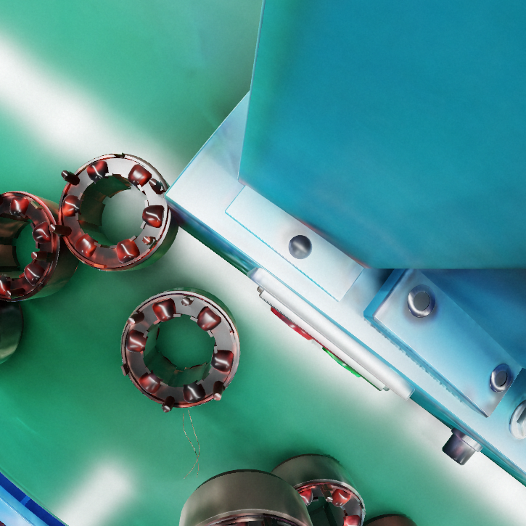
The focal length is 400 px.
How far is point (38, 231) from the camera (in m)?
0.156
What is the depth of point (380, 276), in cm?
13.3
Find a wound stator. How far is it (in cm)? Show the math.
Position in the image: (143, 366)
Edges: (122, 360), (238, 335)
Apparent size = sqrt((238 - 122)^2 + (360 - 335)^2) = 119 px
Physical size ≈ 4.8 cm
Distance = focal length * physical size / apparent size = 400 * 4.8 / 119 = 16.1 cm
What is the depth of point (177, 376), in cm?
17.6
